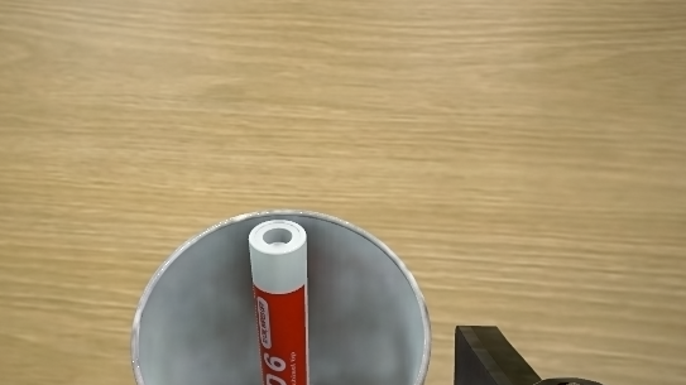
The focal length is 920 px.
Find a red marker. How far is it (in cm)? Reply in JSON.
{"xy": [278, 340], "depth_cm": 30.7}
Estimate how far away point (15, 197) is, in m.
0.46
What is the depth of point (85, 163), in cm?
47.2
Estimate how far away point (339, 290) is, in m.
0.32
